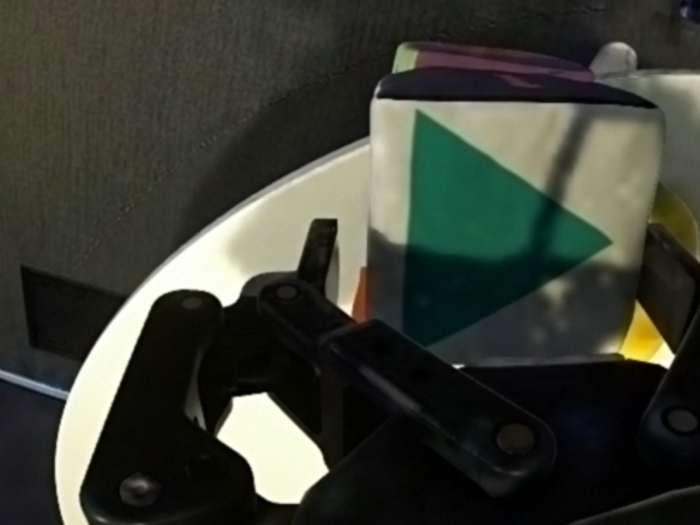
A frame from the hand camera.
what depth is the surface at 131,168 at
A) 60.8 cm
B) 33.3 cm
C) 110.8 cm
C)
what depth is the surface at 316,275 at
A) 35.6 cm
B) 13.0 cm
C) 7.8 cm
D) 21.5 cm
B)
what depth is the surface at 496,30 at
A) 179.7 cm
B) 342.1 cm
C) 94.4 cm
C)
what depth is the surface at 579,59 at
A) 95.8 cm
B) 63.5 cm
A)
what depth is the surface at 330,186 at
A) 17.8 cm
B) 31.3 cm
B)
